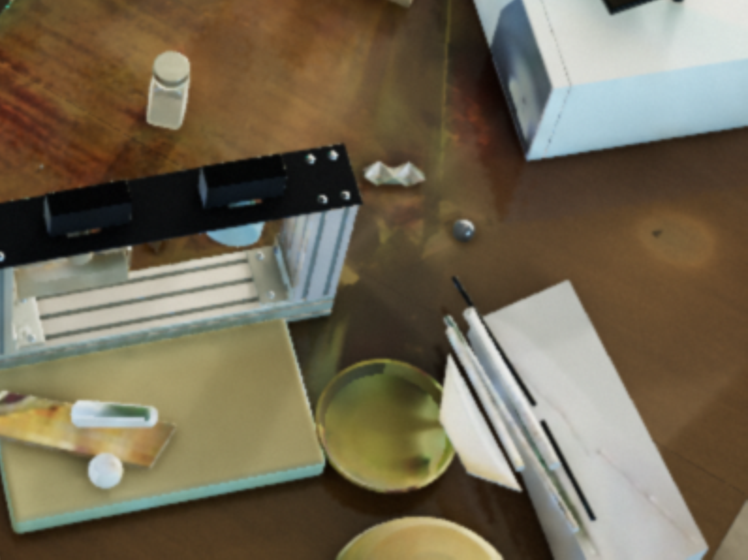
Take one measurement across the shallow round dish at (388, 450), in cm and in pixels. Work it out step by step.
Real size ~ 15.5 cm
Opposite edges: (370, 361), (394, 492)
Size in pixels = sqrt((394 - 370)**2 + (492 - 361)**2) = 133 px
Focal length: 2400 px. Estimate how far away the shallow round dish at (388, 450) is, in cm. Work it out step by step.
Depth = focal length * real size / size in pixels = 2400 * 15.5 / 133 = 279.7 cm
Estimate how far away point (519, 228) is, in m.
2.878
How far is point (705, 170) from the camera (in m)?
2.934
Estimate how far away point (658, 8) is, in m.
2.849
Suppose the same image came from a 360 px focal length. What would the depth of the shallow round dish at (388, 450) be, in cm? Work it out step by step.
Depth = focal length * real size / size in pixels = 360 * 15.5 / 133 = 42.0 cm
